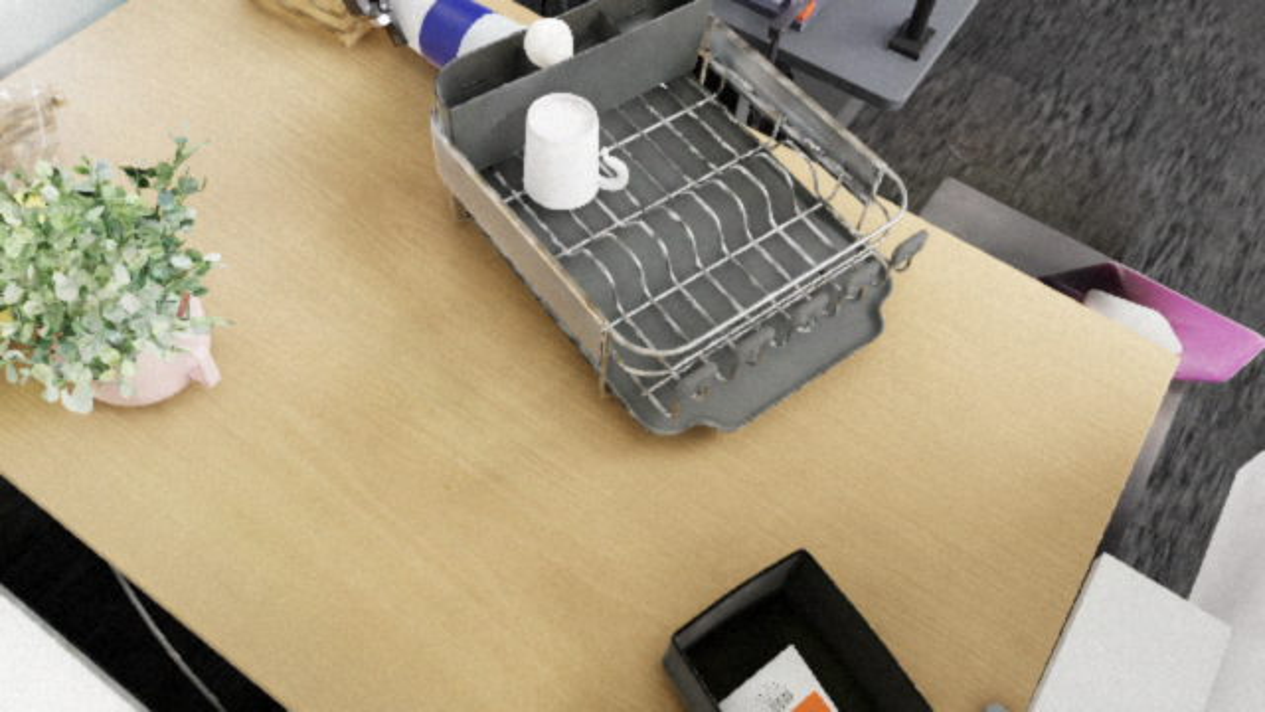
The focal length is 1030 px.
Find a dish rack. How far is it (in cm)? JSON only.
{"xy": [667, 273], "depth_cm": 96.4}
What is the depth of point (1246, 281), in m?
2.060
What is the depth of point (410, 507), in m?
0.851
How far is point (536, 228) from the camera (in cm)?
97.7
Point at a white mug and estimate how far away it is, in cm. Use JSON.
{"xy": [548, 163], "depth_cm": 92.5}
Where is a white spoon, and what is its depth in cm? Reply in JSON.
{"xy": [540, 46], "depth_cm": 91.9}
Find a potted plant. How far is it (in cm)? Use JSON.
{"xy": [141, 313], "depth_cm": 74.4}
